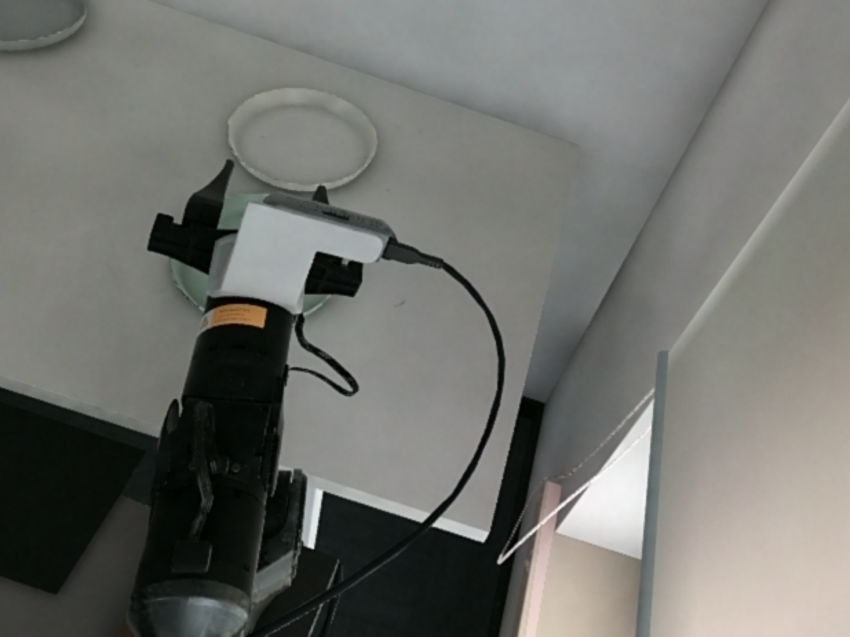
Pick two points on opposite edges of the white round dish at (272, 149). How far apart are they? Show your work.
Actual size ~ 18.5 cm
Edges: (227, 139), (376, 139)
Apparent size = 376 - 227 = 149 px
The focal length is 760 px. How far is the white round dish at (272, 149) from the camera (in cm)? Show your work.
Distance = focal length * actual size / apparent size = 760 * 18.5 / 149 = 94.4 cm
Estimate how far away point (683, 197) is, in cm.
100.6
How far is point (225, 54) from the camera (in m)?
1.066
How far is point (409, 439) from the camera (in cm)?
74.8
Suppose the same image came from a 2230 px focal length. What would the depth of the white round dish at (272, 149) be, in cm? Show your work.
Distance = focal length * actual size / apparent size = 2230 * 18.5 / 149 = 276.9 cm
